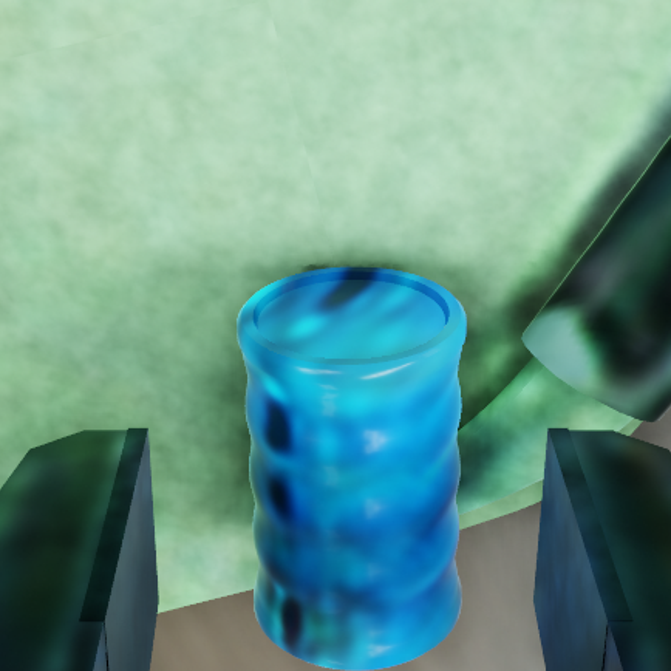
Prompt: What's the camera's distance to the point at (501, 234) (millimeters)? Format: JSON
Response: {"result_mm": 144}

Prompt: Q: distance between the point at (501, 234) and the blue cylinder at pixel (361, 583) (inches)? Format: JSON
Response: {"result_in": 1.5}

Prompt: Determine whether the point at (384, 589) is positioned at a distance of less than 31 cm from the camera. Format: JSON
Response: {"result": true}

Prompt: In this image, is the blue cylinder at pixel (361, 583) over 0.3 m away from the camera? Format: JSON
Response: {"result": false}

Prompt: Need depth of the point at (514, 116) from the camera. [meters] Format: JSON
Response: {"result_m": 0.138}

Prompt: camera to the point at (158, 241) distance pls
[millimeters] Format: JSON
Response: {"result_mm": 145}

